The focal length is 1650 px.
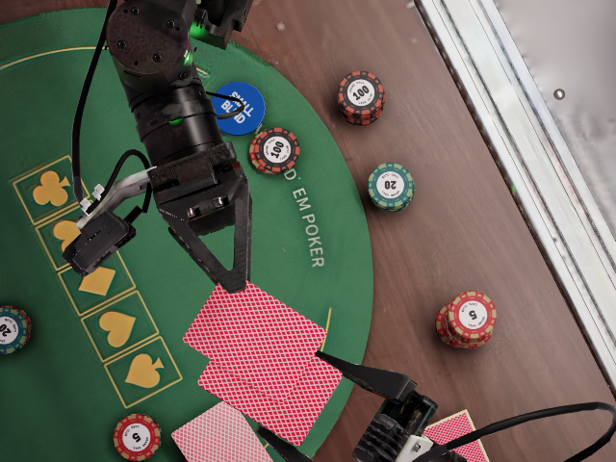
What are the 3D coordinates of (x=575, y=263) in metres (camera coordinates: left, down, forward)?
(-0.237, 0.029, 1.459)

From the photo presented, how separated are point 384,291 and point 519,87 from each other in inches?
8.82

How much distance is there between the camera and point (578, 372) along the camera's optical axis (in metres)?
1.440

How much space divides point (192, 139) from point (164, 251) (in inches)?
10.38

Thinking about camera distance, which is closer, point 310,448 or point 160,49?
point 160,49

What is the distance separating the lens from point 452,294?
1448 millimetres

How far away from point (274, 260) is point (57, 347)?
0.204 metres

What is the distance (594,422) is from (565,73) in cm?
31.1

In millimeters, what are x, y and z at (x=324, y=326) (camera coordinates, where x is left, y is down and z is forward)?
(-15, 84, 1437)

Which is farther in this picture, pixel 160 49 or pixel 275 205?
pixel 275 205

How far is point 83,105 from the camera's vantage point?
1277mm

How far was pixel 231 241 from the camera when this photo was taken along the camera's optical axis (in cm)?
144.7

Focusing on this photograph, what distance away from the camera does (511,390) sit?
1.435 m

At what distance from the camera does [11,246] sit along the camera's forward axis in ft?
4.731

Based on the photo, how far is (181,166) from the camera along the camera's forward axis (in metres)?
1.171

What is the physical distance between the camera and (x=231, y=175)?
1.209 metres
